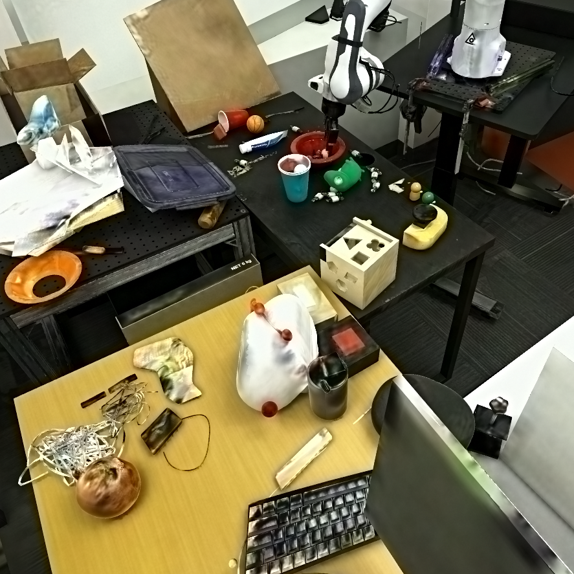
A straight line from the wooden shape sorter cube at (345, 263) to the monitor at (439, 521) would be seventy-two centimetres long.
From the camera, the small dark rectangular block at (154, 435) is more distant than the monitor at (439, 521) by forty-seven centimetres.
The depth of the white plush toy at (269, 333) is one hundred five centimetres.
Measured from the camera, the wooden shape sorter cube at (345, 263) is one hundred twenty-eight centimetres away.
